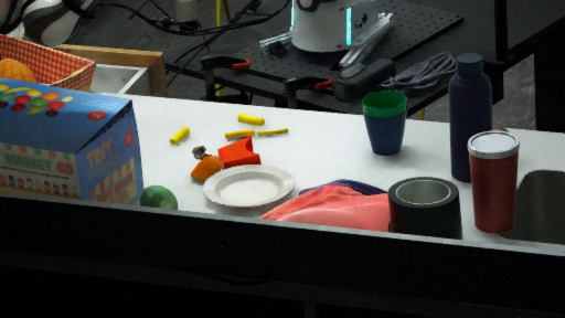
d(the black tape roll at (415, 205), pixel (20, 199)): 2 feet
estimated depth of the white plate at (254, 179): 13 feet
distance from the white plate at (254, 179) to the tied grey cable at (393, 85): 2 feet
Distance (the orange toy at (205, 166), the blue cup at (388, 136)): 1 foot
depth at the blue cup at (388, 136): 13 feet
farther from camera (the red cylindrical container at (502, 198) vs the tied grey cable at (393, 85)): the tied grey cable
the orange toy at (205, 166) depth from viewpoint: 13 feet
